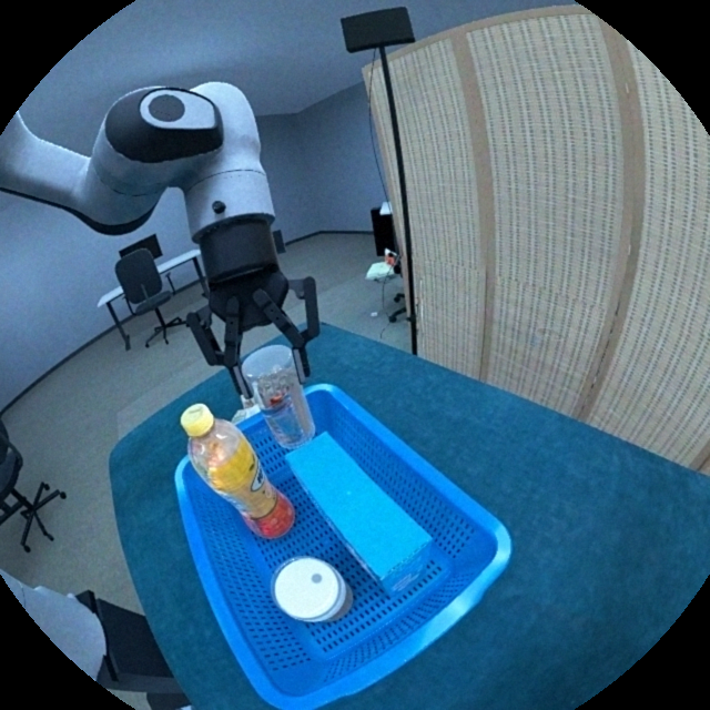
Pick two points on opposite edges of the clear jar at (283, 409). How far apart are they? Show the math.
True span ~ 5.0 cm
Edges: (264, 417), (307, 401)
Span in pixels = sqrt((307 - 264)**2 + (417 - 401)**2) = 46 px
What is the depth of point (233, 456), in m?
0.244
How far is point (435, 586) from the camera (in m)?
0.246
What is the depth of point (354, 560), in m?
0.292
